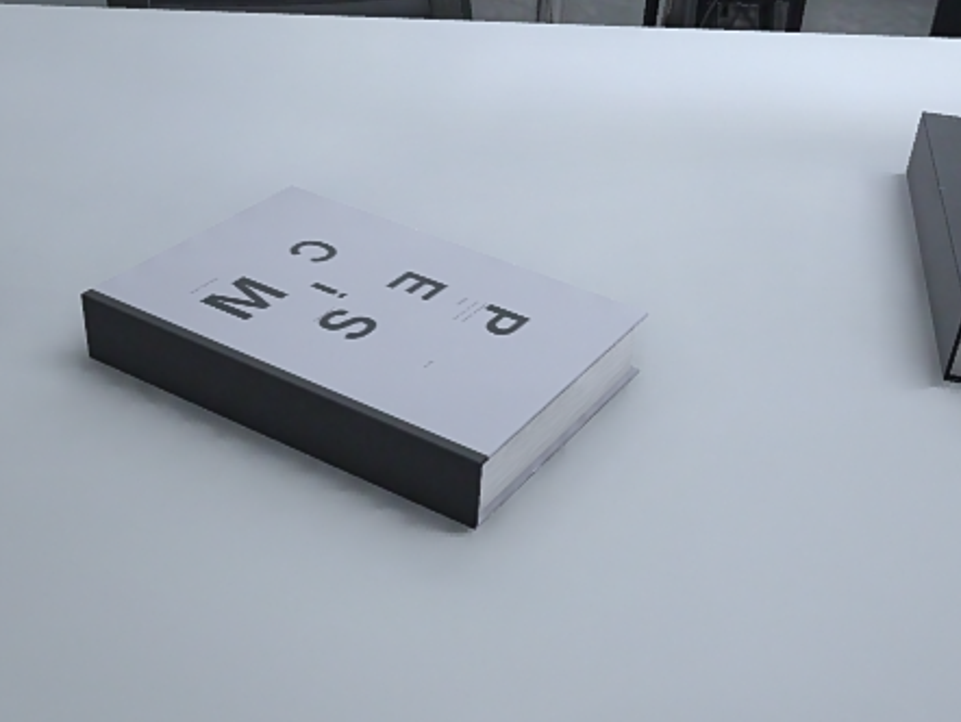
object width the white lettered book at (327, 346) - 225 mm
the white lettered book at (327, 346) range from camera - 581 mm
